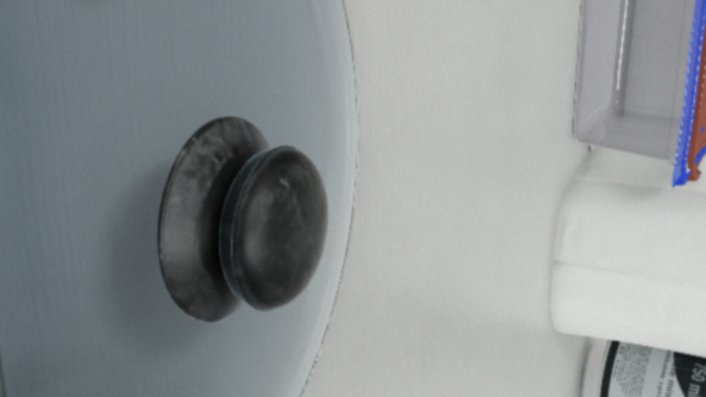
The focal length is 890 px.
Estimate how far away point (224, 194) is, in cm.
24.4
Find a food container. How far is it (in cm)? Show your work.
Location: (625, 89)
Endpoints: (577, 42), (688, 58)
Apparent span = √((688 − 577)² + (58 − 42)²) = 112 px
Real span ≈ 8.0 cm
Depth = focal length × real span / apparent span = 890 × 8.0 / 112 = 63.6 cm
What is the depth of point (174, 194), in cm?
23.7
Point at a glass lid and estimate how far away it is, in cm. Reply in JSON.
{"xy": [44, 216], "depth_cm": 20.8}
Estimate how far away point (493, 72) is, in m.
0.524
